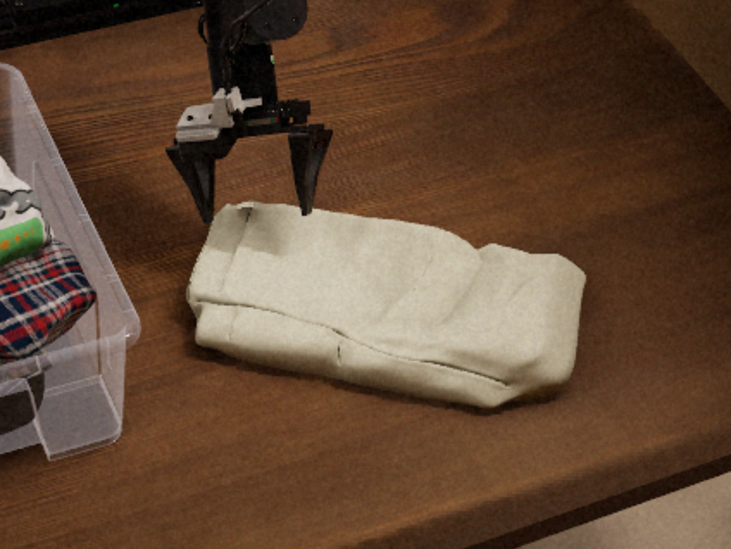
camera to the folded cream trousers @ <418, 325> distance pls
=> ~165 centimetres
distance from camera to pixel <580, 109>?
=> ~192 centimetres
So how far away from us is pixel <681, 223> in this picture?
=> ~180 centimetres
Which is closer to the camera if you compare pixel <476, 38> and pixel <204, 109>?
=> pixel <204, 109>
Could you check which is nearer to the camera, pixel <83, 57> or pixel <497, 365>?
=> pixel <497, 365>
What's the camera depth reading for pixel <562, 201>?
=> ~182 centimetres
